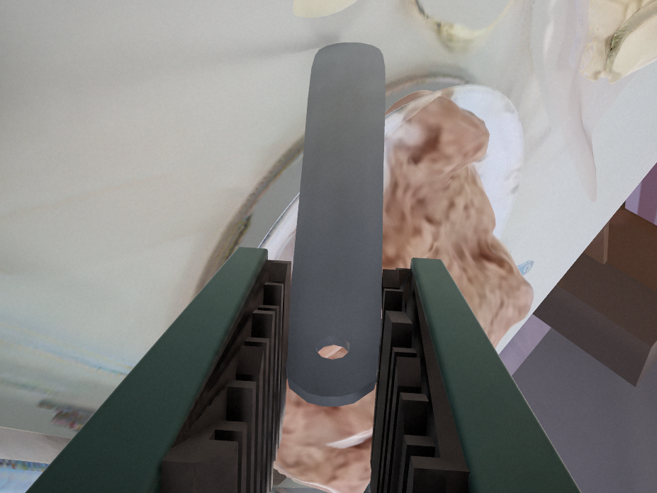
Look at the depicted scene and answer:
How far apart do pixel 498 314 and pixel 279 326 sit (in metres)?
0.240

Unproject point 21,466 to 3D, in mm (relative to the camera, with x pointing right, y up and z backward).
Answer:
(-81, -58, -158)

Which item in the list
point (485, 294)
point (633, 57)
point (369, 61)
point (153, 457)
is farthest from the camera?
point (633, 57)

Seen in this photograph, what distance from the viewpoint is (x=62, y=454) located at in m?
0.037

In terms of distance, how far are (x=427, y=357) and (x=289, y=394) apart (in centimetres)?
21.1

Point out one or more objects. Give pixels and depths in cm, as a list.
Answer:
- grey filling spatula (330, 218): 11.2 cm
- translucent plastic bag (575, 106): 34.4 cm

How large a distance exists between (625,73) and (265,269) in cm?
35.0

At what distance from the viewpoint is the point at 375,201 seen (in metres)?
0.117

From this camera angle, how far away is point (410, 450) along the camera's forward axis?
0.042 meters

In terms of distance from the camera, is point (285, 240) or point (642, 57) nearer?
point (285, 240)

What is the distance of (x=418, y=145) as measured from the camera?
0.257 m

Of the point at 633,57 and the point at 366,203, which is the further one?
the point at 633,57

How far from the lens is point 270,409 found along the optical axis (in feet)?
0.204

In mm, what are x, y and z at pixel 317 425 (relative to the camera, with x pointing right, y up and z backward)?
(-5, -79, -266)

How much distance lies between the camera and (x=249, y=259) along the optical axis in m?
0.074

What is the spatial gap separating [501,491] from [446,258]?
9.35 inches

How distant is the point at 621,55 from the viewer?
334mm

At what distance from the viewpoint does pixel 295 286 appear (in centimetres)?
9.5
